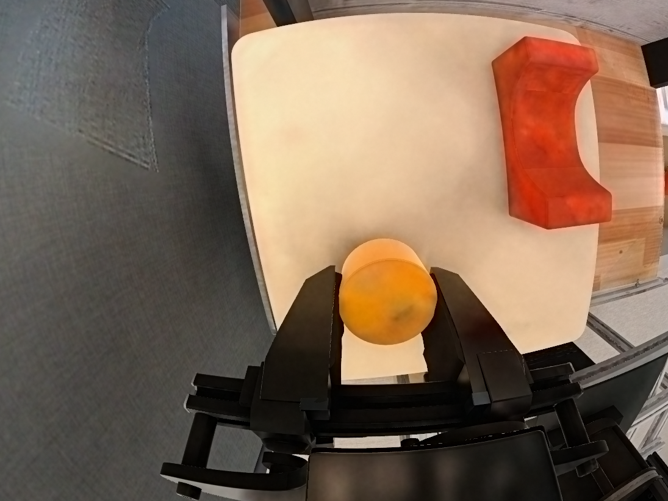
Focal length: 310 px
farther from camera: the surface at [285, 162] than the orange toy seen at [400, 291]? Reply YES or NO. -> YES.
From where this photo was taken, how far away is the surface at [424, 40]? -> ~3.6 inches.
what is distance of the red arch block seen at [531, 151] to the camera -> ~3.4 inches.
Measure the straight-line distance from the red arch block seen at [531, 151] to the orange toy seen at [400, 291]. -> ~2.7 inches.
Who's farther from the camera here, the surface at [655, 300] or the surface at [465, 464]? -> The surface at [655, 300].
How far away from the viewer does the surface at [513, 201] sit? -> ~3.8 inches.
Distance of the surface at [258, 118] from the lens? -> ~4.1 inches.
